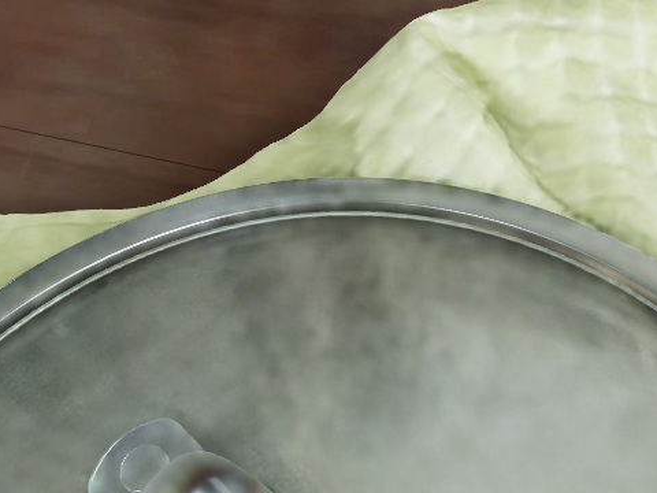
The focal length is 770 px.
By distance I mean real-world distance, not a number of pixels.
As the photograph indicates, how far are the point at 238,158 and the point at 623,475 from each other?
12.5 cm

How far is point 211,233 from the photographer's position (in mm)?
164

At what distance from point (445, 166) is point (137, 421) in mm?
82

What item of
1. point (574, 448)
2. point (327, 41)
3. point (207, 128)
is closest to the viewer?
point (574, 448)

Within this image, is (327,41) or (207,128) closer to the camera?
(207,128)

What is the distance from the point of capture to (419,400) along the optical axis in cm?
13.4

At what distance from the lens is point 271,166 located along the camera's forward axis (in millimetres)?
178

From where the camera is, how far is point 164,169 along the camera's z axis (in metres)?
0.20

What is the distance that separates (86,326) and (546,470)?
0.09m

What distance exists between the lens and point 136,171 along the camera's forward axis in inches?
8.02

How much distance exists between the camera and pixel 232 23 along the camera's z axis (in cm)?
24.4

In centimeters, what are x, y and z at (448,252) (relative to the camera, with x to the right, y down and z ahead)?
(2.5, 0.1, 15.8)

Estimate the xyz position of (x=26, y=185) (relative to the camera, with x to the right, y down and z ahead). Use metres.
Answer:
(-0.077, -0.016, 0.201)

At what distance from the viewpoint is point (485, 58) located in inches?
7.06

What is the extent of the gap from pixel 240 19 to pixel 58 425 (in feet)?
0.49

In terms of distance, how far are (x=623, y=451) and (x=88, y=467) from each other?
0.295ft

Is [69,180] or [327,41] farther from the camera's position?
[327,41]

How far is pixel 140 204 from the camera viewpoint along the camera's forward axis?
19.6 centimetres

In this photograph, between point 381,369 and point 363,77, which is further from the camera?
point 363,77

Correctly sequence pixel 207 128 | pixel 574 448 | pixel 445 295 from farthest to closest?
pixel 207 128
pixel 445 295
pixel 574 448

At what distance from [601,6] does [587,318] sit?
0.260 ft

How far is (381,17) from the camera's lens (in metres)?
0.25

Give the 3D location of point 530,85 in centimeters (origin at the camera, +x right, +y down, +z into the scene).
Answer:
(4.7, -3.7, 17.7)
